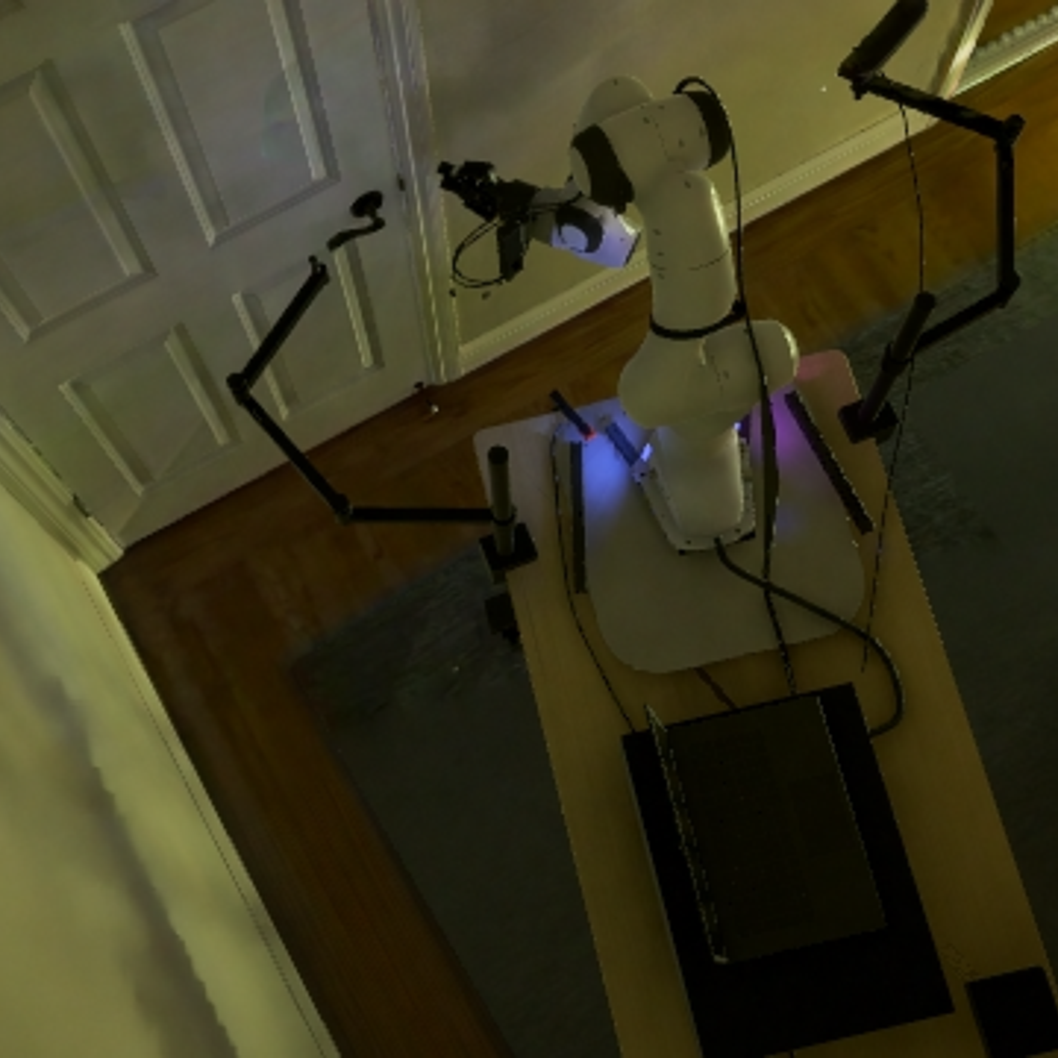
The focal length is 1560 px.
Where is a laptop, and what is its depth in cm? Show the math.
Pixel: (800, 853)
Edges: (738, 714), (799, 945)
Apparent size = √((799 - 738)² + (945 - 714)²) = 239 px
True size ≈ 33.5 cm
Distance from the camera = focal length · true size / apparent size = 1560 · 33.5 / 239 = 218.7 cm
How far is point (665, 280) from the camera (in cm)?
205.7
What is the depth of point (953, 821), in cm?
232.1
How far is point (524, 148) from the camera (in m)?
2.885
